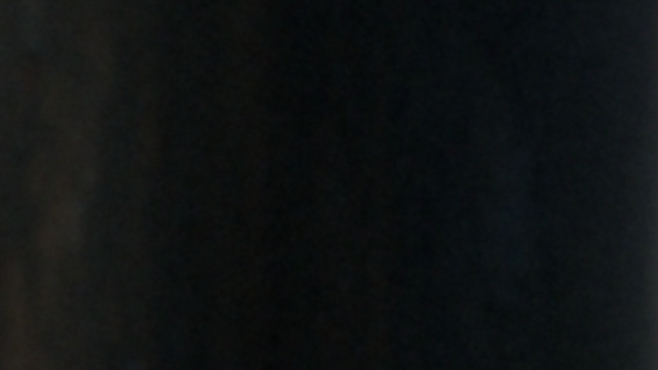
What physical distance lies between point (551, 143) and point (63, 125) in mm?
14

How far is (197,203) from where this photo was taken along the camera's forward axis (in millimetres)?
49

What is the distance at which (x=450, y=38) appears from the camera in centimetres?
4.9

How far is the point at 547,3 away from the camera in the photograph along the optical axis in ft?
0.165

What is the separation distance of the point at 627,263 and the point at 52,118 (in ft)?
0.056

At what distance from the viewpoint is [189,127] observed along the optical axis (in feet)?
0.161

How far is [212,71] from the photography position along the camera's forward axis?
49 mm

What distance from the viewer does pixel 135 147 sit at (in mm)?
50

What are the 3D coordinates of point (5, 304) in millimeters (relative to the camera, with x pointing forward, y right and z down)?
(53, -9, 3)

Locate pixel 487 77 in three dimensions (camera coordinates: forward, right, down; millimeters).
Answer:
(50, 4, -3)

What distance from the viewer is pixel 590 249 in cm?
5.2

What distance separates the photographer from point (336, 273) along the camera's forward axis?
1.93 inches

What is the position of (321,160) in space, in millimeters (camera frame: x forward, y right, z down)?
(49, 0, -1)

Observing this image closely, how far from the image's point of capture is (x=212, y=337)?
0.049 metres
